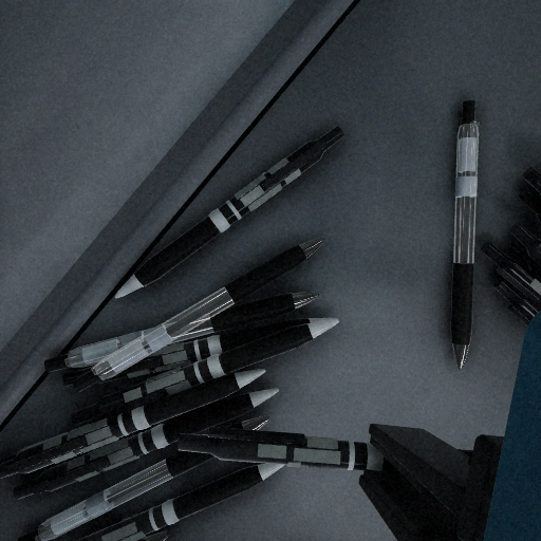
### Which is nearer to us in this shot, pixel x=154, y=68 or the black pen at x=123, y=451?
Pixel x=154, y=68.

### How much distance separates the camera from pixel x=535, y=343?
Roughly 4.1 inches.

### i need the depth for pixel x=76, y=480
Roughly 9.9 inches.

### Let me know the depth of pixel x=219, y=229.
Roughly 9.9 inches.

### depth from camera for pixel x=193, y=198
Roughly 10.1 inches.

### What depth does the camera see pixel x=103, y=217 at?
Roughly 9.3 inches.

### Would you say pixel x=369, y=67 sits under 20 inches away from the camera? True or false?
True.

